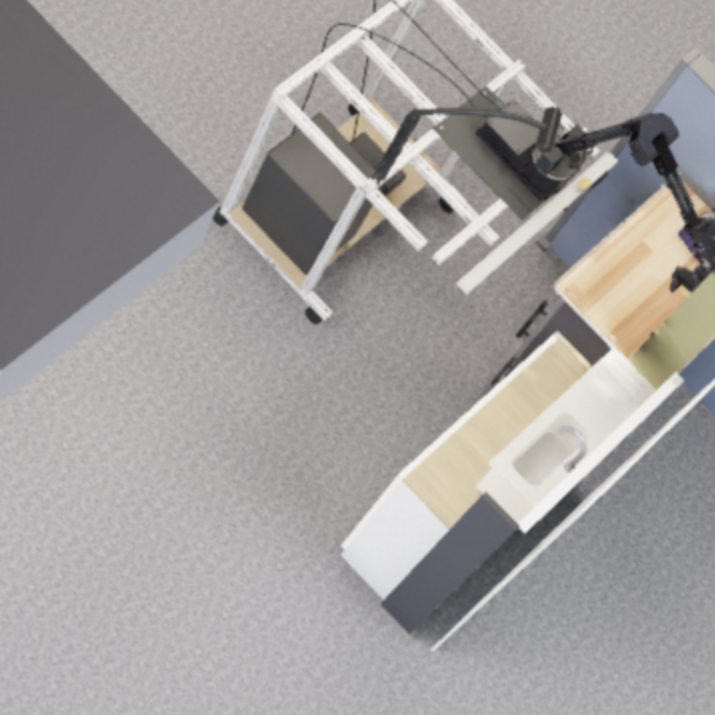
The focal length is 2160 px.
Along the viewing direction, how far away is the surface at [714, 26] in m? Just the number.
5.32
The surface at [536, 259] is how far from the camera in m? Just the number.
4.93
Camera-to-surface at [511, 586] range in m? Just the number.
4.60
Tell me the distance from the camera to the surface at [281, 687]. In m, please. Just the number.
4.38
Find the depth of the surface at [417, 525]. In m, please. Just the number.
4.18
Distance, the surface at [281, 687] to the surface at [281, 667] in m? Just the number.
0.04
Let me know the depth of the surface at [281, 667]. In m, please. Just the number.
4.40
